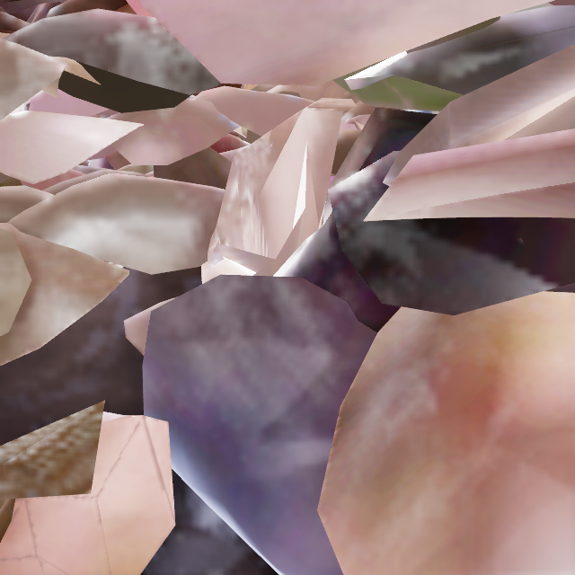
Operator: Could you check if the surface at (338, 333) is closer to the camera than 10 centimetres?
Robot: Yes
Operator: Could you check if the surface at (269, 163) is closer to the camera than 20 centimetres?
Robot: Yes
Operator: Could you check if the surface at (75, 38) is closer to the camera than 10 centimetres?
Robot: Yes
Operator: Could you check if the surface at (517, 370) is closer to the camera than 2 centimetres?
Robot: No
Operator: Could you check if the surface at (262, 316) is closer to the camera than 8 centimetres?
Robot: Yes
Operator: Could you check if the surface at (67, 336) is closer to the camera than 7 centimetres?
Robot: No
Operator: Could you work out the distance between the surface at (517, 370) and the surface at (34, 518)? Tell me briefly.
Robot: Roughly 5.2 centimetres in a straight line.
